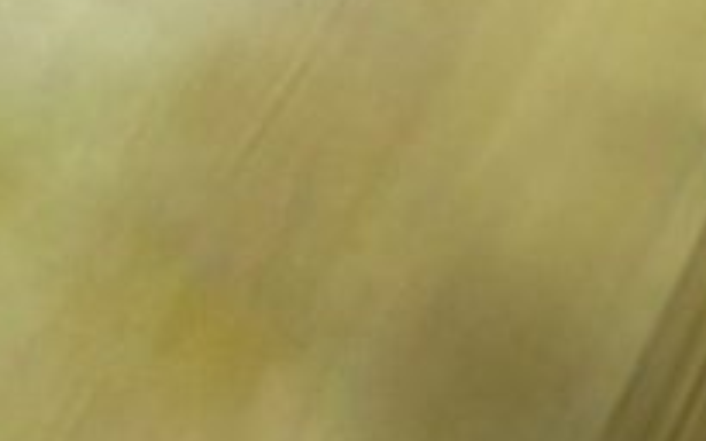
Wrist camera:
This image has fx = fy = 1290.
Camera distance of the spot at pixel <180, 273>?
364 millimeters

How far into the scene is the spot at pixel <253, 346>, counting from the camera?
355 millimeters

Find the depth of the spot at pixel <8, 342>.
359 millimeters

